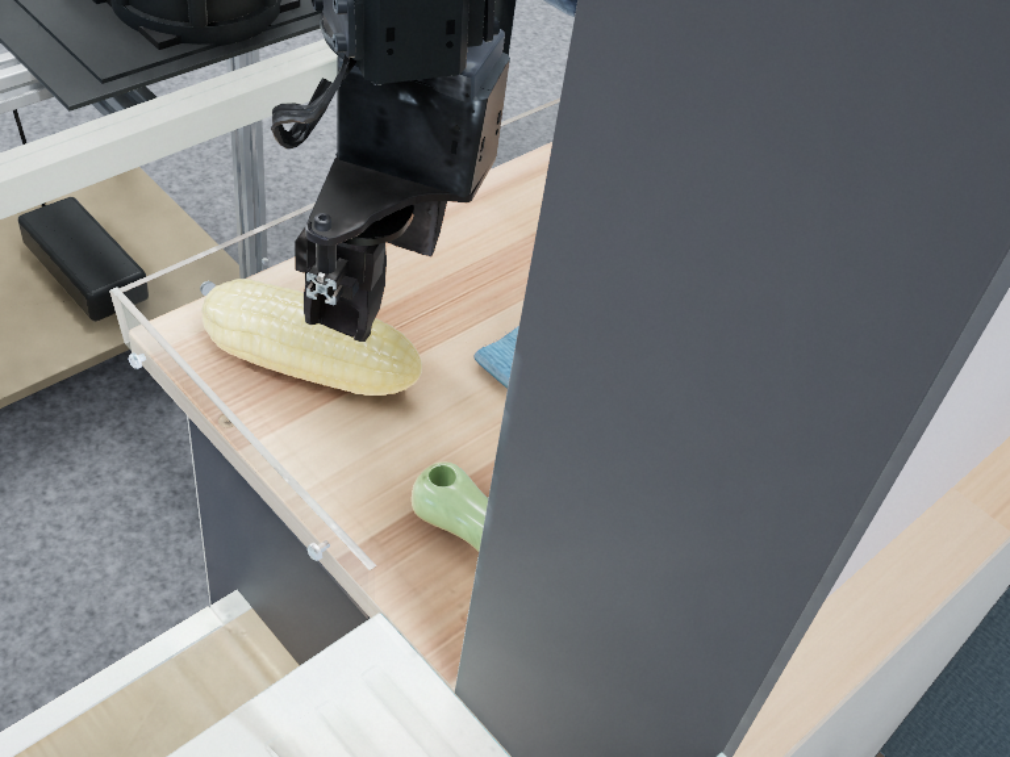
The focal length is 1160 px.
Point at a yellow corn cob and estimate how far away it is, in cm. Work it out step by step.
Location: (284, 343)
Edge pixels: (202, 304), (421, 373)
Size in the image = √((421 − 202)² + (373 − 304)²) = 230 px
True size ≈ 8.8 cm
Distance from the camera = focal length × true size ÷ size in the image = 1160 × 8.8 ÷ 230 = 44.4 cm
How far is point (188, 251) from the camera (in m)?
1.160
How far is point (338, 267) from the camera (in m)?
0.365
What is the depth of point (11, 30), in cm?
59.1
